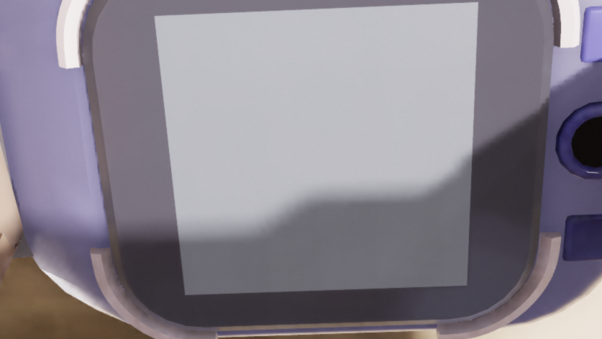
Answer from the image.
Prompt: For this image, is pixel (x=69, y=165) less than 100 millimetres away from the camera? (yes/no)
Response: yes

Prompt: Pixel (x=14, y=74) is how far from the camera? Answer in a sentence.
Response: It's about 72 millimetres away.

Prompt: So how far away from us is pixel (x=488, y=201) in this picture? Tell me briefly.
Response: Roughly 71 millimetres from the viewpoint.

Prompt: i need the depth for pixel (x=547, y=277)
Tell me briefly.
Response: Depth: 75 millimetres.

Prompt: Estimate the distance from the camera to pixel (x=474, y=73). Answer in a sentence.
Response: The camera is 66 millimetres from pixel (x=474, y=73).

Prompt: From the camera, how far is pixel (x=111, y=191)? Answer in a sentence.
Response: It's roughly 71 millimetres from the lens.

Prompt: Say how far pixel (x=488, y=201) is from pixel (x=547, y=277). Tell me briefly.
Response: Best guess: 10 millimetres.

